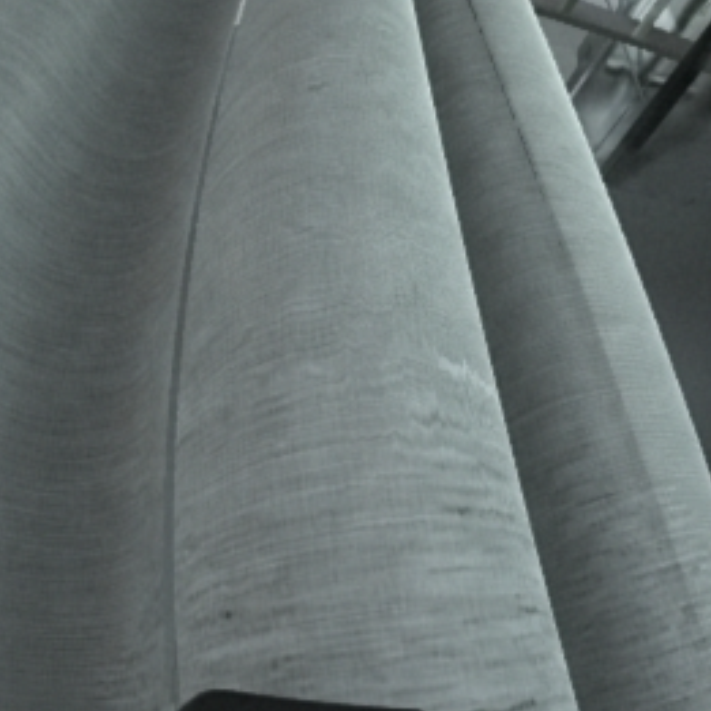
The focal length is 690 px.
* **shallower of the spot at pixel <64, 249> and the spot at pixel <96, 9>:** The spot at pixel <64, 249>.
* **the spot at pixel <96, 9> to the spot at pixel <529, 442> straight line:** 11.8 inches.
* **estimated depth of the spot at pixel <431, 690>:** 4.1 inches.
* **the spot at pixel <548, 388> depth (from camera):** 8.2 inches.
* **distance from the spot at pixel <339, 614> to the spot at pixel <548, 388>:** 4.7 inches.
